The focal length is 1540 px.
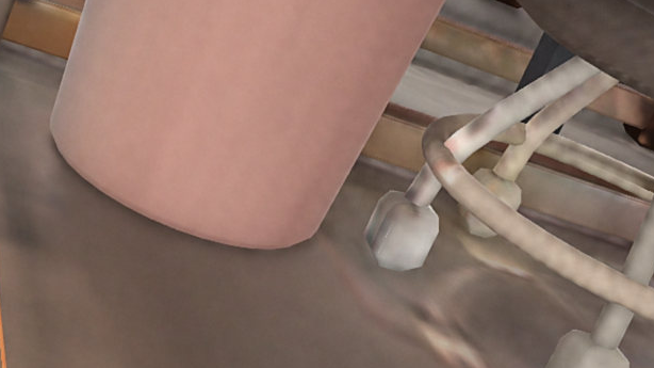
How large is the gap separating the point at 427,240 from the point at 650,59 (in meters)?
0.208

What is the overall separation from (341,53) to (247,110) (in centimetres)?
6.6

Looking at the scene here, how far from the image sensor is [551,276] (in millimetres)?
1198

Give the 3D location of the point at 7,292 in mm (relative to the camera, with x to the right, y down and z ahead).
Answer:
(-166, 56, 796)

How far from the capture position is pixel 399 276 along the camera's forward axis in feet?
3.474

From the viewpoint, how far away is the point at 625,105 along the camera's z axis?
174.5 centimetres

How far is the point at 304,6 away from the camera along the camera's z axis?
90.6 cm

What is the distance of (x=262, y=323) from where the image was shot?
89.4 cm

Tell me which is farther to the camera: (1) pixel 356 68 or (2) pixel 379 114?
(2) pixel 379 114

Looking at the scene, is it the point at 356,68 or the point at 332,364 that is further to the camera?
the point at 356,68

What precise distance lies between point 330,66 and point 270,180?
8.4 cm

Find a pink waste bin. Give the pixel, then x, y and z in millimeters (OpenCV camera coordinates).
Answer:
(183, 57), at (-86, -76, 923)

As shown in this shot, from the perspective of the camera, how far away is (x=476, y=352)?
3.252 ft

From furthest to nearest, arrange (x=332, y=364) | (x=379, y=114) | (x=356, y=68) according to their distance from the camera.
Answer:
(x=379, y=114), (x=356, y=68), (x=332, y=364)

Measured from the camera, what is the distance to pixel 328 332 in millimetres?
922

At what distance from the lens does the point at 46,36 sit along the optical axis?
3.659ft

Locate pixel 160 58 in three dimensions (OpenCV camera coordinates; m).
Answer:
(-0.101, -0.076, 0.929)

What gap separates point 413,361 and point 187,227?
0.164m
